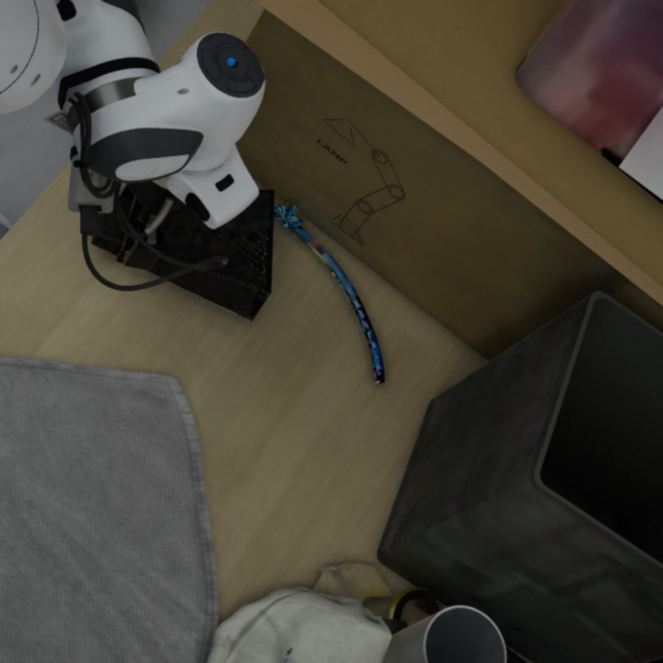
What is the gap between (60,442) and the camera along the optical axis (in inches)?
65.65

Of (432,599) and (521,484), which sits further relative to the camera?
(432,599)

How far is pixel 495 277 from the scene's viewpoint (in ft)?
5.78

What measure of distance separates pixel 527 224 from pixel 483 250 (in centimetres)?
8.8

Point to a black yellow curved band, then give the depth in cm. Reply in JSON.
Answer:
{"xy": [397, 605], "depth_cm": 172.7}

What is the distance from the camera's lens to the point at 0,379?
166.6cm

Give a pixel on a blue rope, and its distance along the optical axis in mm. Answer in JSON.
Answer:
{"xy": [329, 262], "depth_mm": 1869}

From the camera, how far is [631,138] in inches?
63.86

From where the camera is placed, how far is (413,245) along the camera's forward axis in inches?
71.04

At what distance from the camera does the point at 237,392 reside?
1.77 m

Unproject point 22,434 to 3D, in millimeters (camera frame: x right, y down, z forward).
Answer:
(-315, 105, 1654)

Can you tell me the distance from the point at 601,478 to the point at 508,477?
1.074 feet

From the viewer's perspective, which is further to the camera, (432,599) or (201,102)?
(432,599)

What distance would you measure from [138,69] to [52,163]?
537 mm

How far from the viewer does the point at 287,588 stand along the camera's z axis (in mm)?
1709

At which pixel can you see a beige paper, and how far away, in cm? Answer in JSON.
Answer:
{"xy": [345, 582], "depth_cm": 172.1}

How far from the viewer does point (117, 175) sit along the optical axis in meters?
1.49

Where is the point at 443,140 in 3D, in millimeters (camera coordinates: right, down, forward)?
(113, -193, 1637)

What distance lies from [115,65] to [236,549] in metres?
0.54
